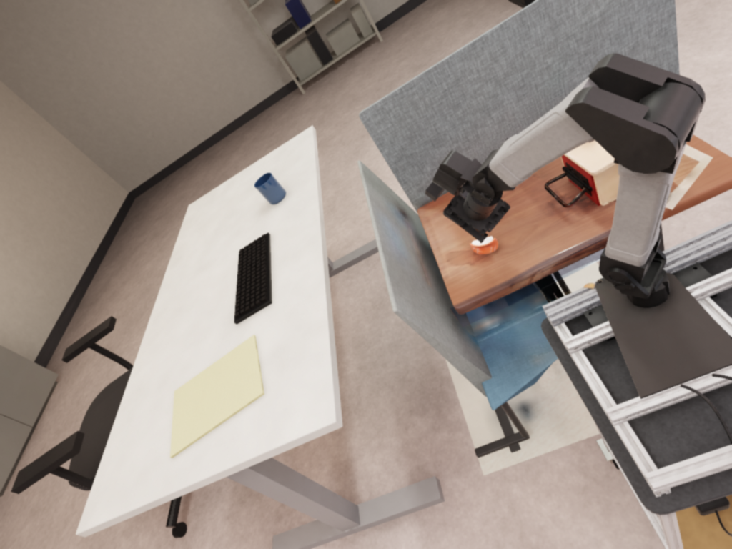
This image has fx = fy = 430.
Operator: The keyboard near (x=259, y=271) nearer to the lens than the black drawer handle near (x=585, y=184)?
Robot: no
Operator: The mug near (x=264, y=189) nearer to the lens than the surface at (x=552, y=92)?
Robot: no
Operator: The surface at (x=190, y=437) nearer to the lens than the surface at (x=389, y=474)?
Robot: yes
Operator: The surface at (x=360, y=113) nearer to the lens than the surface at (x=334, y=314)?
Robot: yes
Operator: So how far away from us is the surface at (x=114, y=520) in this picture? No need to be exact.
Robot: It's about 104 cm away.
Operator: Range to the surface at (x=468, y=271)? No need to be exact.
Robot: About 100 cm.
